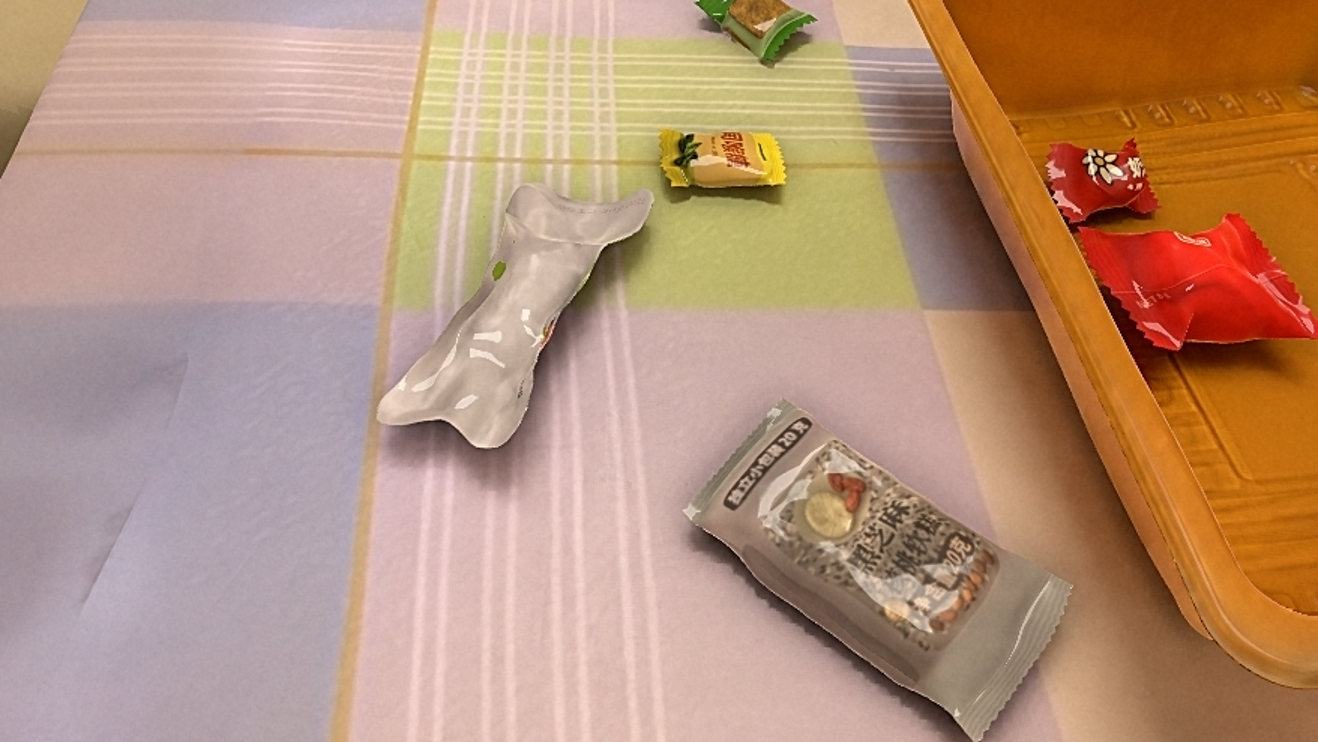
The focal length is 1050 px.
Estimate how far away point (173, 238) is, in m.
0.332
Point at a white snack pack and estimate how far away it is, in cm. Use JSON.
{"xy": [502, 323], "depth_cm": 29.1}
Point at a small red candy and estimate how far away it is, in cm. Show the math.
Pixel: (1114, 187)
Edges: (1054, 184), (1145, 172)
Size in the image = √((1145 − 1054)² + (184 − 172)²) = 92 px
Actual size ≈ 2.9 cm
Depth = focal length × actual size / size in the image = 1050 × 2.9 / 92 = 33.1 cm
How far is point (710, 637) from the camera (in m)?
0.256
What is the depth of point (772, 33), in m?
0.413
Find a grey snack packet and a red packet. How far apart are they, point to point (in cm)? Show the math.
Grey snack packet: pixel (950, 592), depth ≈ 24.3 cm
Red packet: pixel (1152, 283), depth ≈ 30.7 cm
Gap in the image plane ≈ 10.2 cm
Depth gap = 30.7 − 24.3 = 6.4 cm
Straight-line distance = √(gap in the image plane² + depth gap²) = √(10.2² + 6.4²) = 12.0 cm
